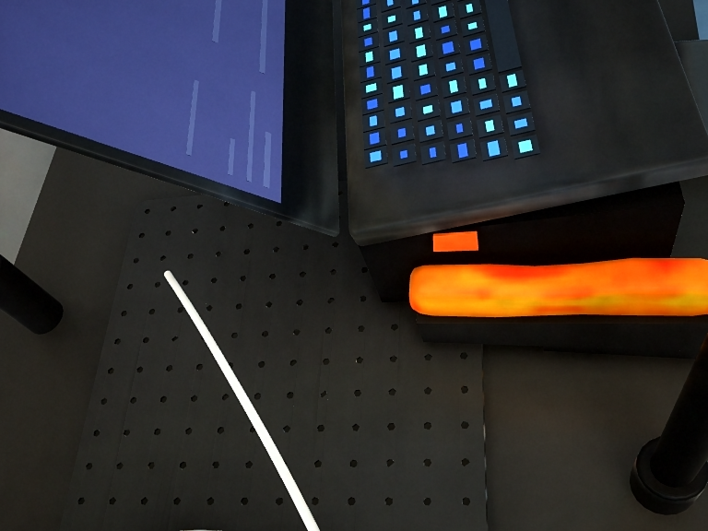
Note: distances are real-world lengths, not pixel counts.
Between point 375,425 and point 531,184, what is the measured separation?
19.9 centimetres

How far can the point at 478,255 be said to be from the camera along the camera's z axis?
501mm

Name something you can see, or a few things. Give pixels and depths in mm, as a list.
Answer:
- orange bar (631,294): 454 mm

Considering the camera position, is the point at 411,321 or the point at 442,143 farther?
the point at 411,321

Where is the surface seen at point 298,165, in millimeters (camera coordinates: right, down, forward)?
(-36, -64, 484)

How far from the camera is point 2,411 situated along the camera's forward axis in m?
0.621

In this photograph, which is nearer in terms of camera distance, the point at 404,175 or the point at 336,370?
the point at 404,175

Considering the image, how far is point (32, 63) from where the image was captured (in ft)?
1.349

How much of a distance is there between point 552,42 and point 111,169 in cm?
43.7

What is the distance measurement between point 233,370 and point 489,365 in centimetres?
19.2

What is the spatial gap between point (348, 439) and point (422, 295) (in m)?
0.118

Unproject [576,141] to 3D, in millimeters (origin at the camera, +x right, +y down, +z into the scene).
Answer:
(133, -74, 452)

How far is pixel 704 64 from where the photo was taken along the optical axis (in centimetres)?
60.4

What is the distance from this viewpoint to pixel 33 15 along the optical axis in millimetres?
427

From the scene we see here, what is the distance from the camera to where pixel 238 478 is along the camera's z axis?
1.743ft

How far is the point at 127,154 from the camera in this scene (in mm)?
417

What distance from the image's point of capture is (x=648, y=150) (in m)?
0.432
